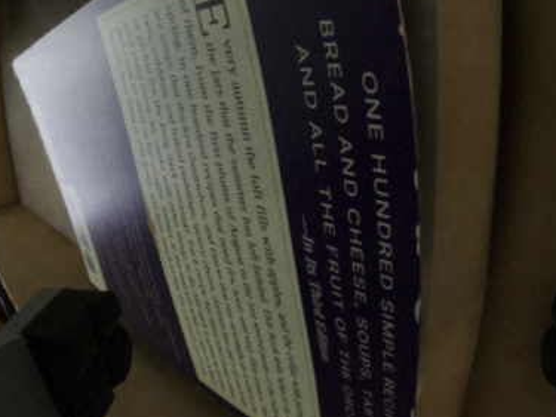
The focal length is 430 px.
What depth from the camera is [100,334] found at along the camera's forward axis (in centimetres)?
6.8

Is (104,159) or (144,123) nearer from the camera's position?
(144,123)

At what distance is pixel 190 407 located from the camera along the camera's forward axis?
5.86 inches

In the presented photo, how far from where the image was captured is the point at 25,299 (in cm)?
23.6

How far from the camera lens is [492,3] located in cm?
6.2

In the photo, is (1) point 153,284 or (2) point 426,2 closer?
(2) point 426,2

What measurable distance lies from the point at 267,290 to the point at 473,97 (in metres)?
0.055

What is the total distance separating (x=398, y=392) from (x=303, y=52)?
0.060 metres

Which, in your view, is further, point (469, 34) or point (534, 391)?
point (534, 391)

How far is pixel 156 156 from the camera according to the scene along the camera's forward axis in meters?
0.106

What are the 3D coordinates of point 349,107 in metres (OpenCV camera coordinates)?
(0.009, -0.013, 0.056)

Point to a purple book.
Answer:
[239,71]

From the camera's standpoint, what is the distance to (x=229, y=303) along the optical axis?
0.106m

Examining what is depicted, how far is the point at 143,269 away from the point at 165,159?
5.7 cm

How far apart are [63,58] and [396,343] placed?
134 mm

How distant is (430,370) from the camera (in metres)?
0.071

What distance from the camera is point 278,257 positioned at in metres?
0.082

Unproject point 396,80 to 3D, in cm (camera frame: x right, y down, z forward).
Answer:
(1.4, -1.5, 4.8)
